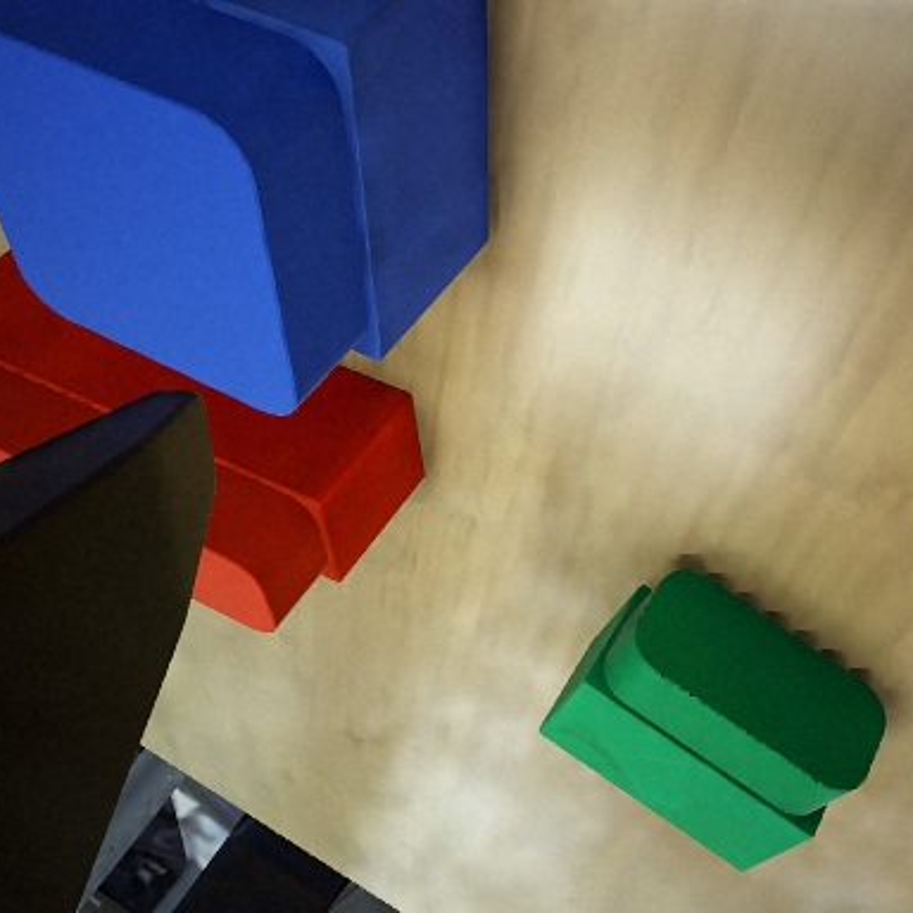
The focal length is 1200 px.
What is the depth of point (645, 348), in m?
0.233
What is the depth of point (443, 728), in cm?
42.0
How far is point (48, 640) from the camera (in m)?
0.081
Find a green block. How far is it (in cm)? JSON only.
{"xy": [740, 681], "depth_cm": 26.2}
